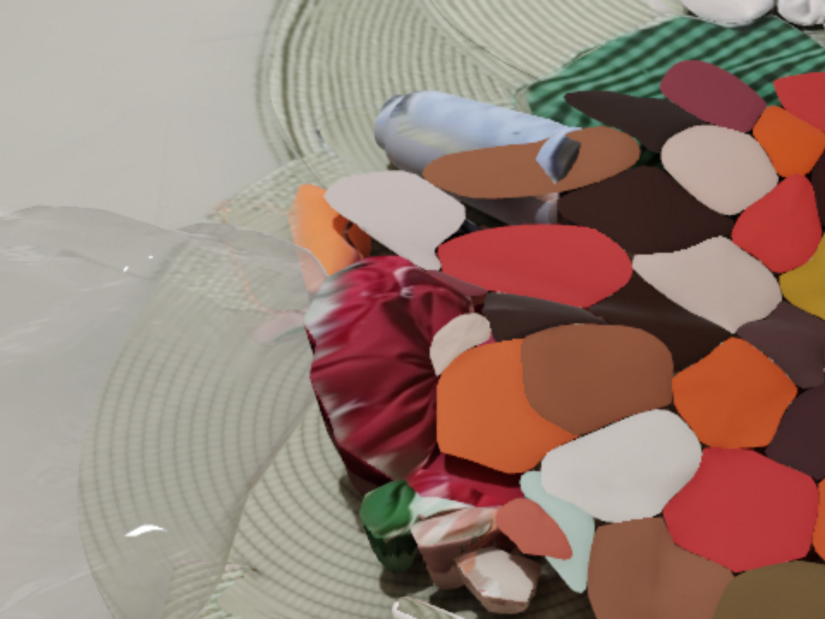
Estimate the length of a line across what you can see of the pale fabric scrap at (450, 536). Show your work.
Real size ≈ 3.6 cm
Edges: (419, 550), (494, 518)
Size in the image = √((494 - 419)² + (550 - 518)²) = 82 px
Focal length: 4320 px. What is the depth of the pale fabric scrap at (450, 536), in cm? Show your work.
Distance = focal length · real size / size in the image = 4320 · 3.6 / 82 = 189.7 cm
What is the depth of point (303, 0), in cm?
222.3
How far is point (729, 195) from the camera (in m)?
2.022
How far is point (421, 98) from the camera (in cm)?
209.0
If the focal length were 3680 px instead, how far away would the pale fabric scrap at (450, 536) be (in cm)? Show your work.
Distance = focal length · real size / size in the image = 3680 · 3.6 / 82 = 161.6 cm
